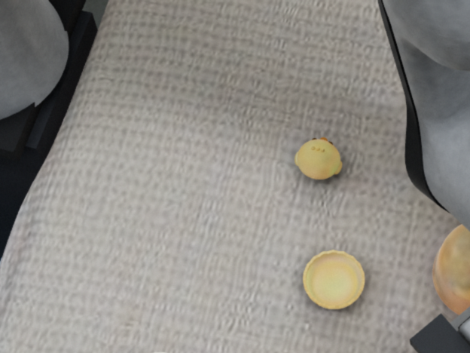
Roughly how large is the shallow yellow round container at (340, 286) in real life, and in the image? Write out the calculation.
Actual span: about 4.7 cm
Edges: (302, 279), (364, 279)
Span in the image = 364 - 302 = 62 px
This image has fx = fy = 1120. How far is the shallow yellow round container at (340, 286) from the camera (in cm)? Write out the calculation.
Distance = focal length * actual span / span in the image = 1120 * 4.7 / 62 = 84.9 cm
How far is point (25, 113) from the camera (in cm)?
93.3
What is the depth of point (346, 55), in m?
0.956
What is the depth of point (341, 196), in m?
0.903
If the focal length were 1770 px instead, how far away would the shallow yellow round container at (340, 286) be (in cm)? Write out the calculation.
Distance = focal length * actual span / span in the image = 1770 * 4.7 / 62 = 134.2 cm
